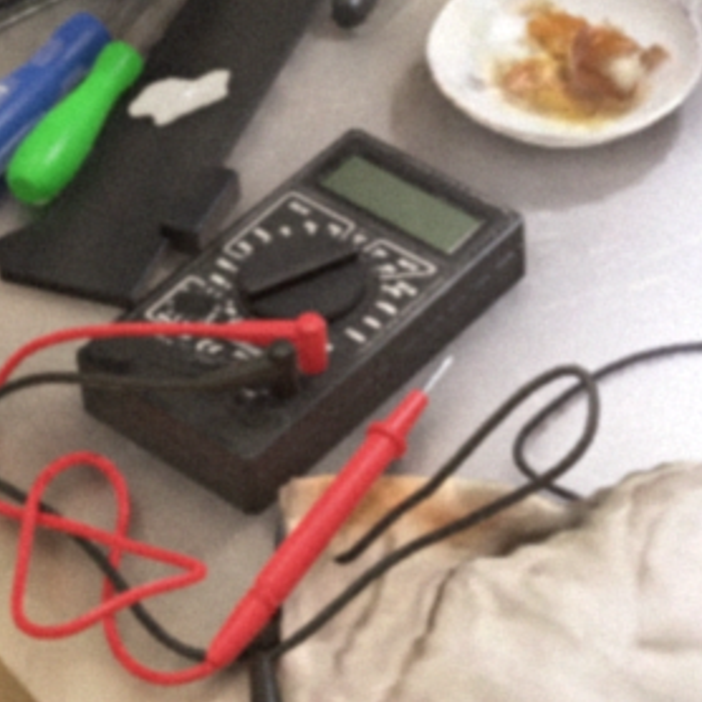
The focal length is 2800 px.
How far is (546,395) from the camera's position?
0.804 meters

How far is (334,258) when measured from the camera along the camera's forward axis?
80.4 centimetres

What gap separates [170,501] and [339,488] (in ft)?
0.170

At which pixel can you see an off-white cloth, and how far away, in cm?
(662, 650), 72.4 cm

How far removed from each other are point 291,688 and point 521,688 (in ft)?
0.207

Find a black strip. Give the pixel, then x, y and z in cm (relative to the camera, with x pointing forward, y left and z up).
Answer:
[162,208], at (85.9, 5.8, 4.4)

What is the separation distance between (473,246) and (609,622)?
0.137 m

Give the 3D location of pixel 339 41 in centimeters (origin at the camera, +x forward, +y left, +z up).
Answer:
(91.9, 0.4, 10.2)

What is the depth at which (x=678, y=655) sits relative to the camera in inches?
28.51

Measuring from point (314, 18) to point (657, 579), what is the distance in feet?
0.891

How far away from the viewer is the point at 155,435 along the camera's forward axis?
2.583 feet

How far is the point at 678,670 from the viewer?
72.2cm

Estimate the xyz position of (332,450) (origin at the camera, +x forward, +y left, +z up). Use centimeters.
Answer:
(79.4, 0.5, -2.8)

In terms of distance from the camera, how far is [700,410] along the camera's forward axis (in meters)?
0.797

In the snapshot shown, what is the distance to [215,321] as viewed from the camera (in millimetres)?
799

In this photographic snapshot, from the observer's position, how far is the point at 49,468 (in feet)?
2.565
